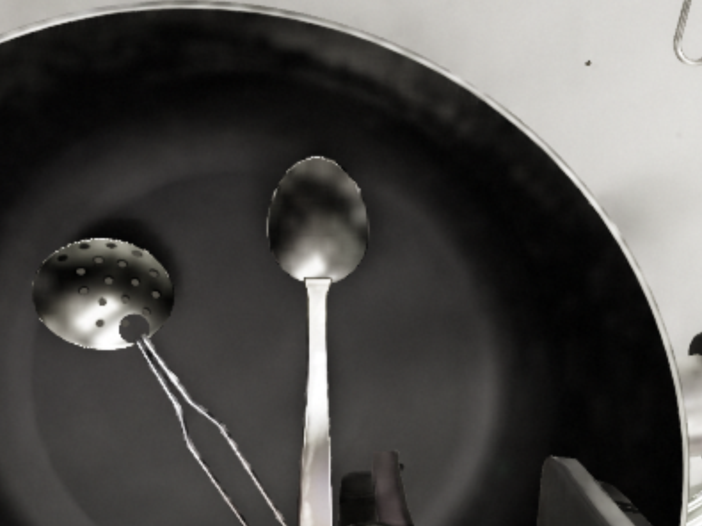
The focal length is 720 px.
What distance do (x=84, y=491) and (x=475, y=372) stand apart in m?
0.162

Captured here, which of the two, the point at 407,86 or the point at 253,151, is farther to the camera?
the point at 253,151

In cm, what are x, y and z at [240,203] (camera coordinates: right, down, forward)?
(-4.1, -2.2, 26.7)

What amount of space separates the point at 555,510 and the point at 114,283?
7.04 inches

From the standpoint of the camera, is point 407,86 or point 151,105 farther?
point 151,105

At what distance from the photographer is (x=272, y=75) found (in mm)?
238

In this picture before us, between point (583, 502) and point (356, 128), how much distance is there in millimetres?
158

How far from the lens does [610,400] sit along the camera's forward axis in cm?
22.0

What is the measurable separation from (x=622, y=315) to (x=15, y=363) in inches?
8.54

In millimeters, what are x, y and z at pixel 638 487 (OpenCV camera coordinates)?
(81, 63, 201)

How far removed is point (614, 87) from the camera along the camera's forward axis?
0.887 ft

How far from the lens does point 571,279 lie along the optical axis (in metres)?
0.225

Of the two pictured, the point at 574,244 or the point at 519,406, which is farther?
the point at 519,406

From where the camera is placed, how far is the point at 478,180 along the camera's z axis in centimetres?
24.7

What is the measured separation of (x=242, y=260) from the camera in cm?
27.0

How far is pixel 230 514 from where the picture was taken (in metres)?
0.283

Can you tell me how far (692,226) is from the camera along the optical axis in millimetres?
279
